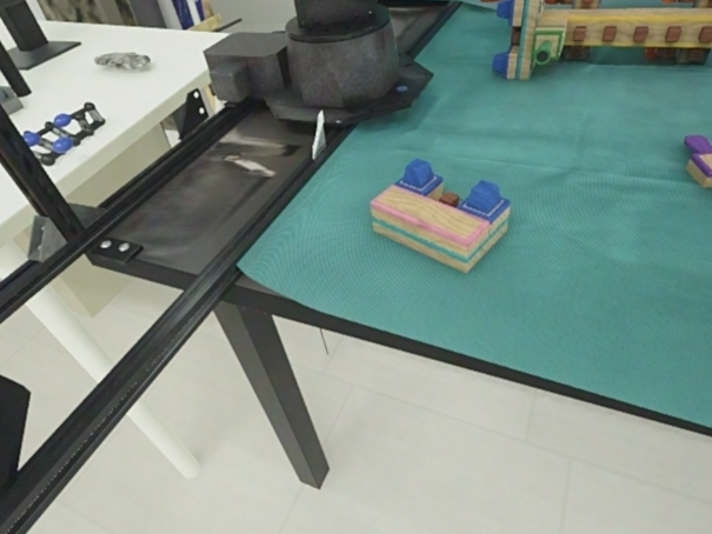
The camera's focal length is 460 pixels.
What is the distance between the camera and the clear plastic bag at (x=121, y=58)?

around 86.7 centimetres

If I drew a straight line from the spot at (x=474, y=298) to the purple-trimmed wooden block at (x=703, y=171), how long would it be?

around 24.0 centimetres

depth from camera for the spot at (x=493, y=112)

around 54.6 centimetres

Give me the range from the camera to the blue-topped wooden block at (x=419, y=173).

around 39.0 centimetres

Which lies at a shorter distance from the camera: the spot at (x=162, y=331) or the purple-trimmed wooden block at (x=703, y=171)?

the spot at (x=162, y=331)

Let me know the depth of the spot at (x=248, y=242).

around 39.3 centimetres

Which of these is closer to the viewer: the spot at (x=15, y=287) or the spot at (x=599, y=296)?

the spot at (x=599, y=296)

